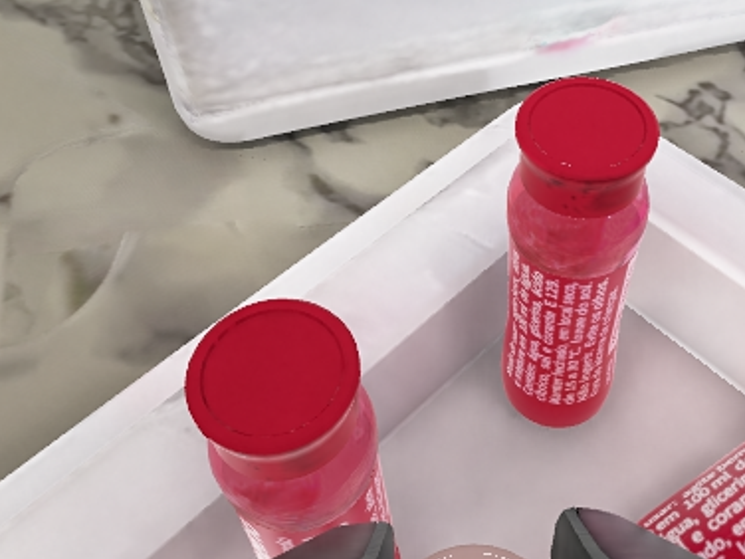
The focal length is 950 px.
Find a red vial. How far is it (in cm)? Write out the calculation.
Location: (553, 373)
Opposite edges: (509, 292), (623, 305)
Apparent size = √((623 - 509)² + (305 - 292)²) = 115 px
Actual size ≈ 1.7 cm
Distance = focal length · actual size / apparent size = 950 · 1.7 / 115 = 14.0 cm
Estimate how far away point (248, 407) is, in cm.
9.5
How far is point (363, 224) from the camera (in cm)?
18.5
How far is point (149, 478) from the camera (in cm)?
13.7
